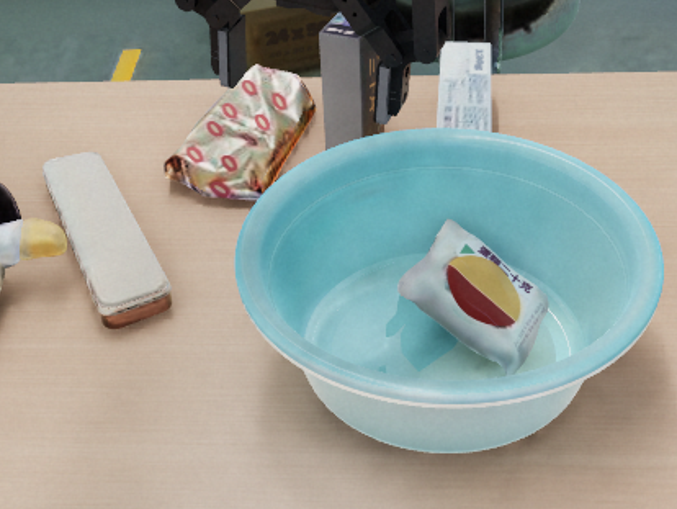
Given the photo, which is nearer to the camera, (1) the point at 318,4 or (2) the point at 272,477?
(1) the point at 318,4

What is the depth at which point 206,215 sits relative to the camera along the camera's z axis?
831 millimetres

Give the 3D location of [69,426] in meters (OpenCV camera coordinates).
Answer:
(-0.160, 0.102, 0.675)

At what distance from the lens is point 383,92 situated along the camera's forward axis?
603 millimetres

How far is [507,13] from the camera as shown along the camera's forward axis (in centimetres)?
139.2

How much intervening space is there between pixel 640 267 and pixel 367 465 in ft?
0.62

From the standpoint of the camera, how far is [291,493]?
629mm

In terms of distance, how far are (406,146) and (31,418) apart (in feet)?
0.95

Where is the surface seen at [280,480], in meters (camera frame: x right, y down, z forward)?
(-0.033, 0.127, 0.637)

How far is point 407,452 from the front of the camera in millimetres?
649

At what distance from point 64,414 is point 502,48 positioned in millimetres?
884

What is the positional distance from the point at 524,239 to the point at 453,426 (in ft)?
0.58

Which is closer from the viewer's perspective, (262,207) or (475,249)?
(262,207)

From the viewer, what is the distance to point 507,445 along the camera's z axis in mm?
649

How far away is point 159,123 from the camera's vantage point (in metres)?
0.93

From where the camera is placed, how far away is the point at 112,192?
32.44 inches

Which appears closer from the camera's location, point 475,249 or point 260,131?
point 475,249
